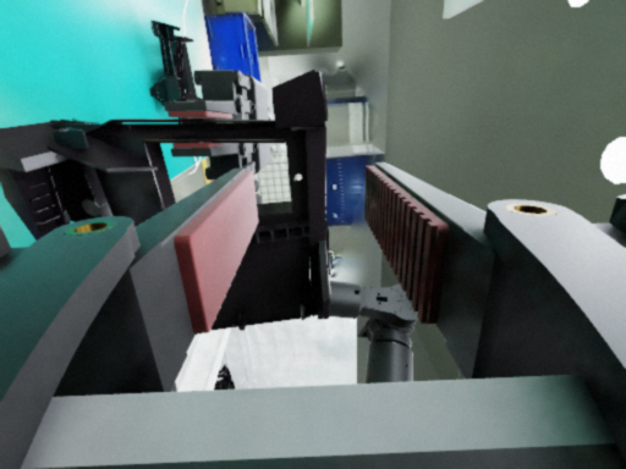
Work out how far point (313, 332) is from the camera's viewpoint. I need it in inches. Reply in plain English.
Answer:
Measured from the camera, point (313, 332) is 68.5 in away.
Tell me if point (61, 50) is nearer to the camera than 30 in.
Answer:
Yep.
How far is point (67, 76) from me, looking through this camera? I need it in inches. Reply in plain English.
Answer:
In this image, the depth of point (67, 76) is roughly 17.9 in.
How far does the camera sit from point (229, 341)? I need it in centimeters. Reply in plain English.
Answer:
The distance between the lens and point (229, 341) is 174.5 cm.
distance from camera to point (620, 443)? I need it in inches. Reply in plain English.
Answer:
The depth of point (620, 443) is 0.7 in.
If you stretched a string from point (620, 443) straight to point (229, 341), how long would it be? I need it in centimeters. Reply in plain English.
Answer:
Point (620, 443) and point (229, 341) sit about 188.6 cm from each other.
